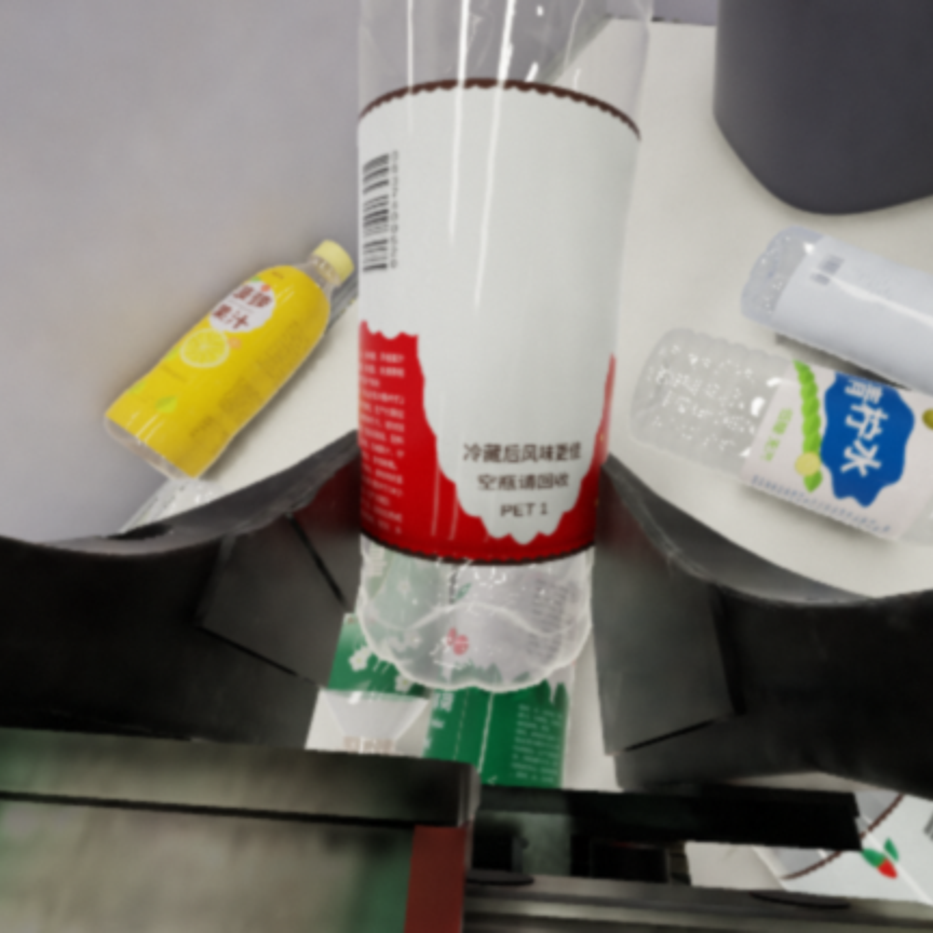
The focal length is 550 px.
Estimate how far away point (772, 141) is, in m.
0.37
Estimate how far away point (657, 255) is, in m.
0.41
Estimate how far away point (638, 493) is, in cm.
11.0
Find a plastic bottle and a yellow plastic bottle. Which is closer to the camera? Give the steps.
Plastic bottle: pixel (495, 458), depth: about 11.2 cm
Yellow plastic bottle: pixel (217, 366), depth: about 37.0 cm
Depths: 11.2 < 37.0
Closer: plastic bottle
